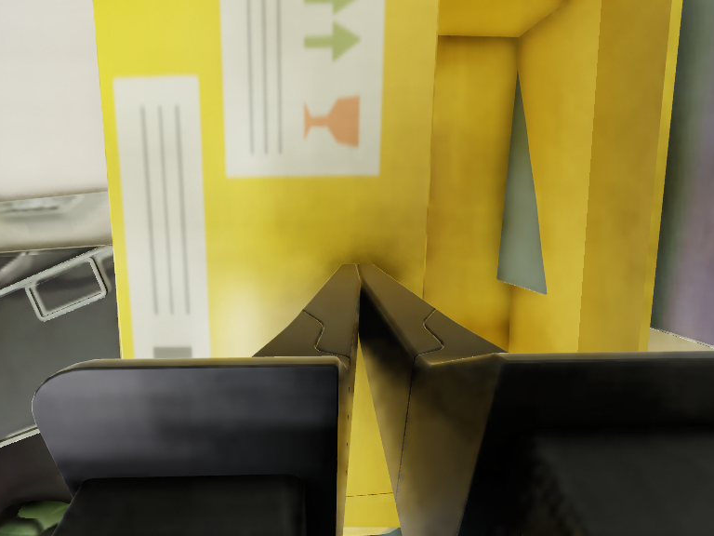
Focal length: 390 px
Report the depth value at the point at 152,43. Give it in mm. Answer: 99
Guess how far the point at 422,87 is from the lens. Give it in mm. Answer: 106
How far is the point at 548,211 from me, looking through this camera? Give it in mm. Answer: 173
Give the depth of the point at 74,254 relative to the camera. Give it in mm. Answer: 176
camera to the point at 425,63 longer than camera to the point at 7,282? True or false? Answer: false
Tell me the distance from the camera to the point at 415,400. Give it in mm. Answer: 62
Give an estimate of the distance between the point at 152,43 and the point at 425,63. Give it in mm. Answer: 71
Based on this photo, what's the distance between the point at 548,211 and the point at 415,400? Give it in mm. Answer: 141
